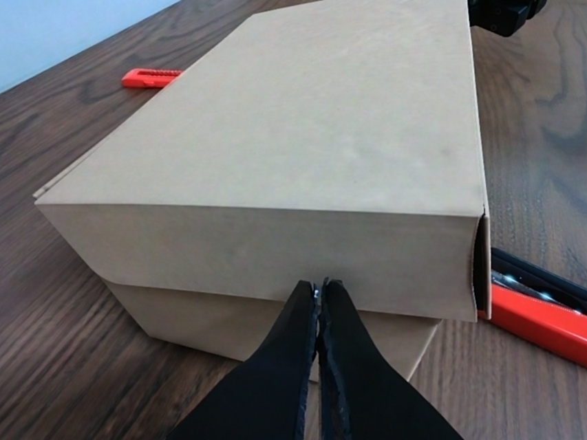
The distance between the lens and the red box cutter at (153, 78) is 38.0 cm.
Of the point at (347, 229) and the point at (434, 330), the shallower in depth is the point at (347, 229).
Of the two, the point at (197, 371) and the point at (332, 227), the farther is the point at (197, 371).
